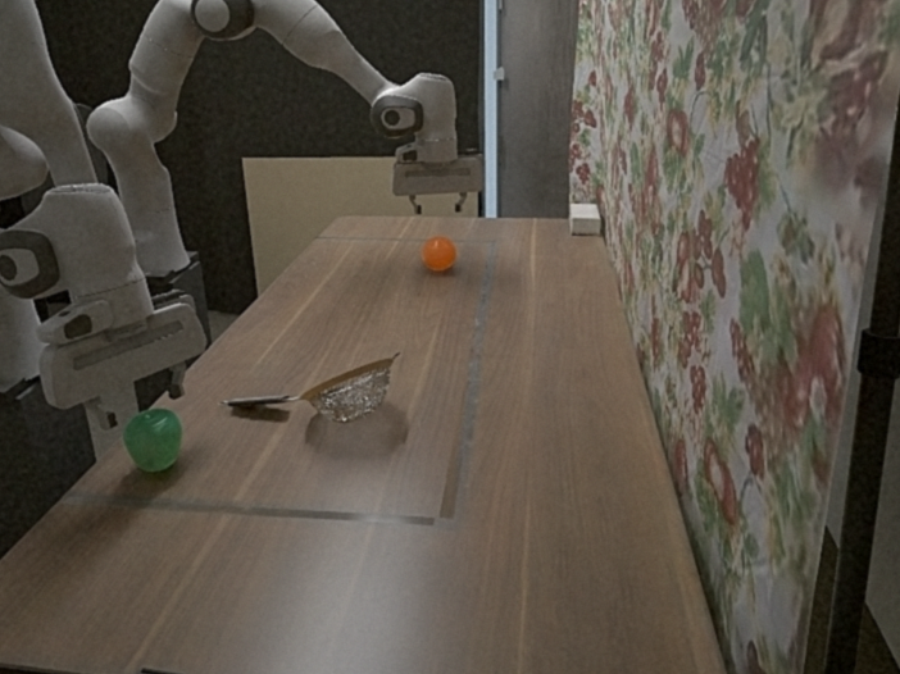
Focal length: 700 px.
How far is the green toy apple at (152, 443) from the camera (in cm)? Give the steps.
Actual span ≈ 7.8 cm
Edges: (152, 408), (152, 471)
Span in pixels = 471 - 408 = 63 px
Depth = focal length * actual span / span in pixels = 700 * 7.8 / 63 = 86.7 cm
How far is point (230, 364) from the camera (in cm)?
117.7
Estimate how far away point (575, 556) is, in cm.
73.7
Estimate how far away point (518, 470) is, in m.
0.88
